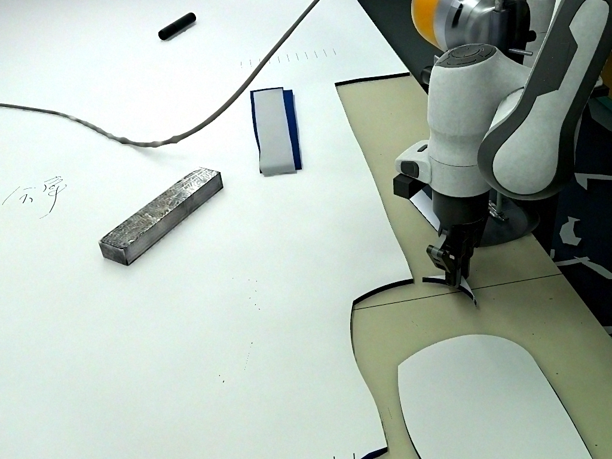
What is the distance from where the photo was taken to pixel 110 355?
930mm

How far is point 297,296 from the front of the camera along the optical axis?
99.2 cm

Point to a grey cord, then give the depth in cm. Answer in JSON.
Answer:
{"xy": [220, 110], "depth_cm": 125.7}

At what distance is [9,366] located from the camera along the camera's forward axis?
0.93 meters

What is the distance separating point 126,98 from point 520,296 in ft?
3.67

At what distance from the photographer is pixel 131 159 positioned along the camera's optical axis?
1.40 metres

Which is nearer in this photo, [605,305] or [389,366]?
[389,366]

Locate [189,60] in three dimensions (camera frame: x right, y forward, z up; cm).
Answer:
(-32.4, 184.1, 46.9)

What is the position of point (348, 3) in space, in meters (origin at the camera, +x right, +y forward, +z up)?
(0.136, 2.112, 0.719)

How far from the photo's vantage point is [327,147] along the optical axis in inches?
53.33

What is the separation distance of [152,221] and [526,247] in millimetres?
617

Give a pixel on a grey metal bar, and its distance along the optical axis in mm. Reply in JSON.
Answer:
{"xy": [167, 218], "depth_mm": 1149}

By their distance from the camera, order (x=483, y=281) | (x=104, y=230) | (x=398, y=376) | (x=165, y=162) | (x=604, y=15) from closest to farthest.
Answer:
(x=604, y=15)
(x=398, y=376)
(x=483, y=281)
(x=104, y=230)
(x=165, y=162)

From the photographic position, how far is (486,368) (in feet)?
2.78

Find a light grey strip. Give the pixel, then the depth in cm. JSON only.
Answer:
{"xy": [277, 133], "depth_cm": 140.4}

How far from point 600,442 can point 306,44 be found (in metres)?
1.37

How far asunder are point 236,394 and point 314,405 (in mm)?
103

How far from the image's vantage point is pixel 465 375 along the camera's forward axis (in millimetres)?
842

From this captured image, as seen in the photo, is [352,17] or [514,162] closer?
[514,162]

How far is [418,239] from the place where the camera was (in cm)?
109.3

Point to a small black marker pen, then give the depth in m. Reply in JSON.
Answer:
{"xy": [178, 24], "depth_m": 2.025}
